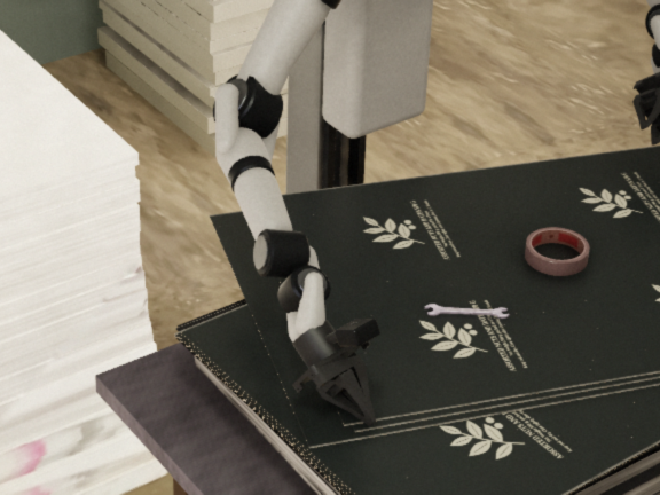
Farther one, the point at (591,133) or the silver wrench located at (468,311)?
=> The point at (591,133) is more distant.
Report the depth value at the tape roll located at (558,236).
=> 8.2 feet, roughly.
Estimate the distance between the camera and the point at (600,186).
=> Somewhere near 8.7 feet.
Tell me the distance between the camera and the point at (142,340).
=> About 10.3 feet.
